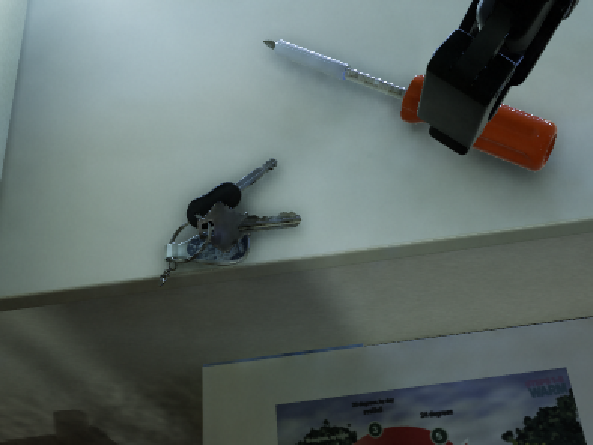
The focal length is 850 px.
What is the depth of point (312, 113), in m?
0.52
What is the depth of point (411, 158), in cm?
49.3
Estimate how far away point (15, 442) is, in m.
0.71
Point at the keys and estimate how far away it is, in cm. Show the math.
Location: (214, 244)
Edge pixels: (204, 195), (237, 262)
Size in the image = sqrt((237 - 204)**2 + (262 - 195)**2) = 75 px
Physical size ~ 4.3 cm
Distance = focal length * physical size / size in the image = 850 * 4.3 / 75 = 48.7 cm
